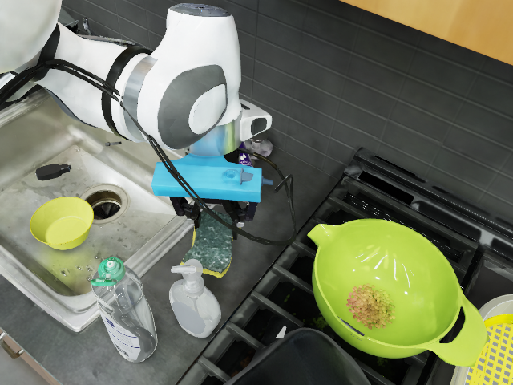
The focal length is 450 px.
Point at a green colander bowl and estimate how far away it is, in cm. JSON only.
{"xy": [422, 271], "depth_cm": 63.8}
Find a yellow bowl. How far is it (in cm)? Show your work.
Pixel: (61, 223)
Opposite edges: (37, 208), (88, 234)
Apparent span = sqrt((88 - 37)^2 + (234 - 208)^2) = 57 px
Real span: about 12.6 cm
Depth = focal length * real span / apparent span = 450 * 12.6 / 57 = 99.5 cm
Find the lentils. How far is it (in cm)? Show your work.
Pixel: (365, 310)
Opposite edges: (352, 291), (389, 319)
Apparent span = sqrt((389 - 352)^2 + (319 - 291)^2) = 46 px
Real span: about 6.2 cm
Depth = focal length * real span / apparent span = 450 * 6.2 / 46 = 60.7 cm
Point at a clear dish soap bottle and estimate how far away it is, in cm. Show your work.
Pixel: (139, 335)
Opposite edges: (101, 317), (148, 301)
Apparent span = sqrt((148 - 101)^2 + (317 - 301)^2) = 50 px
Real span: about 6.7 cm
Depth = focal length * real span / apparent span = 450 * 6.7 / 50 = 60.3 cm
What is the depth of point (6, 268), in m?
0.76
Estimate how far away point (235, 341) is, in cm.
63.8
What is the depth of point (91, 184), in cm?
107.3
